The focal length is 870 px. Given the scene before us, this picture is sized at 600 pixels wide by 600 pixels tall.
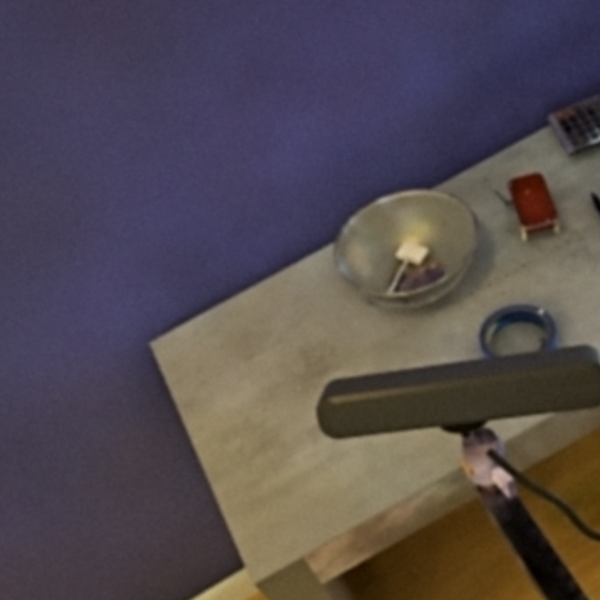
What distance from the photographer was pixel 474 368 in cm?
51.9

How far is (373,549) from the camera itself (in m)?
1.039

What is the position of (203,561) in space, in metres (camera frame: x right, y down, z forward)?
(-0.190, 0.516, 1.676)

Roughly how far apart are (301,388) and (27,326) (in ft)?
1.260

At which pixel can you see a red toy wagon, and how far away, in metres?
[525, 199], 1.217 metres

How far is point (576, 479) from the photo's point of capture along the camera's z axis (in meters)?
1.752

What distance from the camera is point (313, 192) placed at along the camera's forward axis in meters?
1.258

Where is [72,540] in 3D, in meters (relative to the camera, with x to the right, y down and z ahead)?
(-0.393, 0.418, 1.479)

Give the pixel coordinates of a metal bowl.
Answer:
[404, 211]

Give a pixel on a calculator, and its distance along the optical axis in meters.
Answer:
(585,116), 1.309 meters

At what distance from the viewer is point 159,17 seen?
1019 millimetres

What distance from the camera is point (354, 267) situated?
121.8cm

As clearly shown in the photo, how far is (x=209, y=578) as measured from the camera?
171.9 centimetres

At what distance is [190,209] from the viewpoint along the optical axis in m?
1.186

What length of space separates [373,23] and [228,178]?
274 mm
